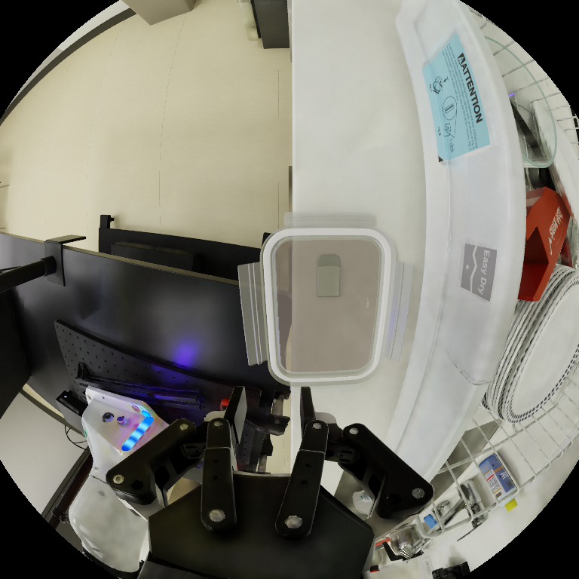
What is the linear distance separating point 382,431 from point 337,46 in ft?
1.709

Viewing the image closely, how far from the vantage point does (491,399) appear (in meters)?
0.211

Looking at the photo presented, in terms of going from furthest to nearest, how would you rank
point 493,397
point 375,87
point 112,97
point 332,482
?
point 112,97
point 332,482
point 493,397
point 375,87

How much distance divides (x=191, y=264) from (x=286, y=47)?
1.217 m

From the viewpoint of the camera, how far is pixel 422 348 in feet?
0.599

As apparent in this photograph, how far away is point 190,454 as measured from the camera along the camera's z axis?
0.093 metres

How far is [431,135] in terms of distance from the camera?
13.4cm

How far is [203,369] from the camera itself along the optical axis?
1.036 feet

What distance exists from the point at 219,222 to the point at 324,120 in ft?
3.053

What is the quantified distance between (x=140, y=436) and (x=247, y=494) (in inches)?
11.45

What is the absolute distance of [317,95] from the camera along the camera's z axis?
17.3 centimetres

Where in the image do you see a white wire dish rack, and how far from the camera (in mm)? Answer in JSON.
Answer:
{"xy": [440, 399], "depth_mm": 143}

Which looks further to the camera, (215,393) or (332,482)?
(332,482)

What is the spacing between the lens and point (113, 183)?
95.7 centimetres

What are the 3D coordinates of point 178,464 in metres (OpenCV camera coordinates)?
(-0.061, 0.096, 0.091)

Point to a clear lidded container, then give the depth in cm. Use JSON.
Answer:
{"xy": [329, 292], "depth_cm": 22.6}

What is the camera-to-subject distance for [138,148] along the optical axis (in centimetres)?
90.2

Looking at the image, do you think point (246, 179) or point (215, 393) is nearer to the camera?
point (215, 393)

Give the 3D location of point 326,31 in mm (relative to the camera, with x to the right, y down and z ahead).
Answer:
(42, -294, 142)
